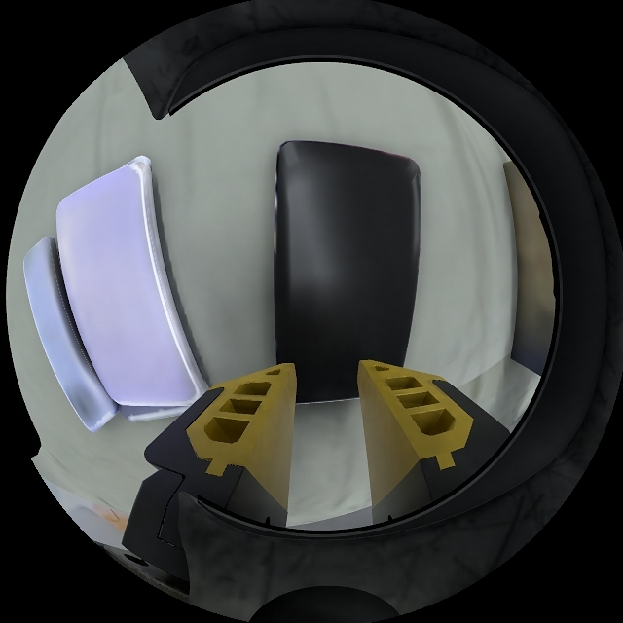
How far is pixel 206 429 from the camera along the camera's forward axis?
4.6 centimetres

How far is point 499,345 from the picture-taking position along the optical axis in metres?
0.169

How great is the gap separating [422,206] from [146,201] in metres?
0.173

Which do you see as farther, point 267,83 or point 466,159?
point 466,159

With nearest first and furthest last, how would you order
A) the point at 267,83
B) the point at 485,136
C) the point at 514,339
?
1. the point at 267,83
2. the point at 485,136
3. the point at 514,339

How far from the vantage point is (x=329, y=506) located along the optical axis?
0.190 metres

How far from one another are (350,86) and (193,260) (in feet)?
0.543

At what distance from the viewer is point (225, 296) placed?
0.123 m

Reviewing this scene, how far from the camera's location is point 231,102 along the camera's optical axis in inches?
3.53

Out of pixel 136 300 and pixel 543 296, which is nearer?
pixel 136 300

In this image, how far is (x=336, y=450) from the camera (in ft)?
0.542

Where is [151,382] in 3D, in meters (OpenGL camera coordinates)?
(-0.101, -0.044, -0.107)

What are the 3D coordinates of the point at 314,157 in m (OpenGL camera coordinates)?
(0.002, 0.087, -0.102)

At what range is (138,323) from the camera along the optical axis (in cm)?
9.8

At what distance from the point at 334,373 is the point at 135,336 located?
0.125 metres

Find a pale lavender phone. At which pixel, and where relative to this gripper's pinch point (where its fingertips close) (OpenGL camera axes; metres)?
(116, 257), offset (-0.119, 0.058, 0.009)

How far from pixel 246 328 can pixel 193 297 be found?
0.127 feet

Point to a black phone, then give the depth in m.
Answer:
(372, 205), 0.114 m

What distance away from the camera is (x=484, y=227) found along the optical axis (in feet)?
0.447
